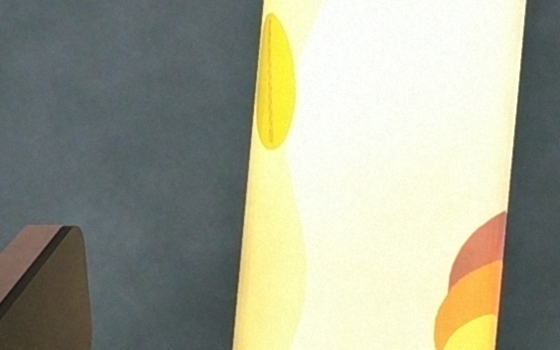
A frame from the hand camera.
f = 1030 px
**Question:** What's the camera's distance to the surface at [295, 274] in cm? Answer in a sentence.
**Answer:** Measured from the camera, the surface at [295, 274] is 22.0 cm away.

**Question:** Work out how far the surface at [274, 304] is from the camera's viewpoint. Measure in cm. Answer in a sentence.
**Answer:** The distance from the camera to the surface at [274, 304] is 22.2 cm.

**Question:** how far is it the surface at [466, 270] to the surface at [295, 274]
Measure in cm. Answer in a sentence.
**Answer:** distance from the surface at [466, 270] to the surface at [295, 274] is roughly 3.6 cm

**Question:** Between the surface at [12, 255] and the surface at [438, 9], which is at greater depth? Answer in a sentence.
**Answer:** Out of the surface at [12, 255] and the surface at [438, 9], the one further from the camera is the surface at [438, 9].

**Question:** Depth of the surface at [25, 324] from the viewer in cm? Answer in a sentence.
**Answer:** The surface at [25, 324] is at a depth of 12.8 cm.

